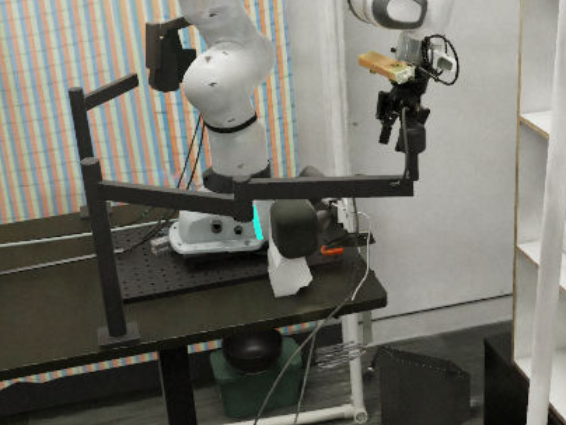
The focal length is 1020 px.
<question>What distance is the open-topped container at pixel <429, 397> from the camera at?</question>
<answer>9 feet.</answer>
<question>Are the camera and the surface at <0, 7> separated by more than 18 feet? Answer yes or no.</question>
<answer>No.</answer>
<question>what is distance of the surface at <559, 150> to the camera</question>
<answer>5 feet.</answer>
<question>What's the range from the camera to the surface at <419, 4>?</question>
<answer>6 feet.</answer>
